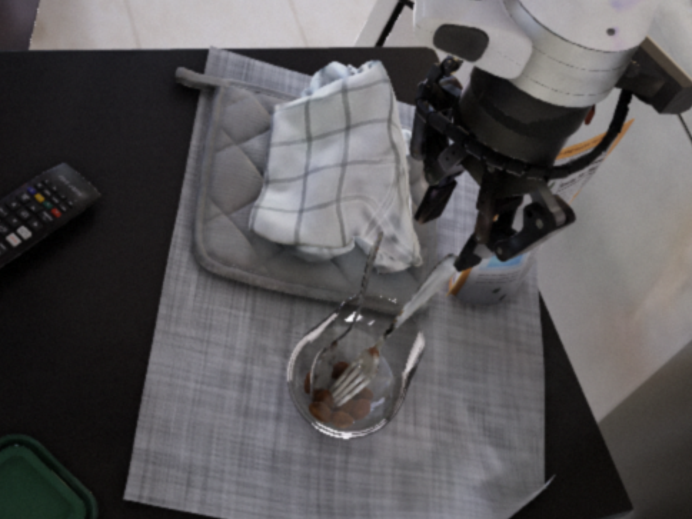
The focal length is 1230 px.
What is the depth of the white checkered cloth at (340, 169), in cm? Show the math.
Physical size: about 12.4 cm
Endpoints: (264, 178), (407, 162)
Size in the image = sqrt((407 - 264)^2 + (178 - 162)^2) = 144 px
Distance from the camera = focal length * physical size / size in the image = 1230 * 12.4 / 144 = 105.9 cm
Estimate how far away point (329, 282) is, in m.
1.017
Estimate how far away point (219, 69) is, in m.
1.119
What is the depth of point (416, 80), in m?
1.213
